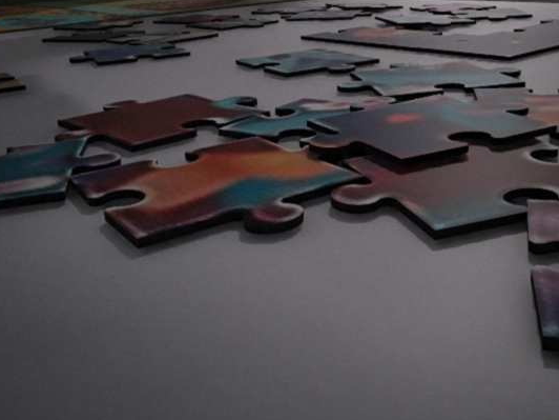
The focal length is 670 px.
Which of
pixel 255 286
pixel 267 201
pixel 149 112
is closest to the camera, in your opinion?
pixel 255 286

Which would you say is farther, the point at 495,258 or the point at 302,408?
the point at 495,258

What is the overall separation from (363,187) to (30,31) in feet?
1.434

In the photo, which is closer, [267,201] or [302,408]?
[302,408]

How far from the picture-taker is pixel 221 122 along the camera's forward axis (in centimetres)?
19.0

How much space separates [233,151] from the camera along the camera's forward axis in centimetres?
16.2

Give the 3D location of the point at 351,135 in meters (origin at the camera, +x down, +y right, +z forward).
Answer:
(-0.018, 0.017, 0.158)

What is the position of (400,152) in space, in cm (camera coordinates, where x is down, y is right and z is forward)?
(-1.2, 2.6, 14.3)

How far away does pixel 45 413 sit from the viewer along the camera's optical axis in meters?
0.078

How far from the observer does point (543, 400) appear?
0.072m

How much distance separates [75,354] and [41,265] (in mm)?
31

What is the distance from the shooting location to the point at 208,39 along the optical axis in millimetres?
391

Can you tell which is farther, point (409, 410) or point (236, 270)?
point (236, 270)

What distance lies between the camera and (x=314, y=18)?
0.449 meters

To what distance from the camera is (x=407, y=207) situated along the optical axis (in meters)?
0.120

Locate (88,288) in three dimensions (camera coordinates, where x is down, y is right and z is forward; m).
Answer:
(0.012, -0.029, 0.105)

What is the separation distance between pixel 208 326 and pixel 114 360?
0.013 m

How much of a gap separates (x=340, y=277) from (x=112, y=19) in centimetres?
47.9

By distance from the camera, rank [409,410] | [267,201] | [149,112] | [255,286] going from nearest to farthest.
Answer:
[409,410]
[255,286]
[267,201]
[149,112]

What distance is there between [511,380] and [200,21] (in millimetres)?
430

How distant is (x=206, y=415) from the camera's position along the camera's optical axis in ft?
0.245

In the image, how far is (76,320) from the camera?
0.097 m

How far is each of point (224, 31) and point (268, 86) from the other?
0.643 feet
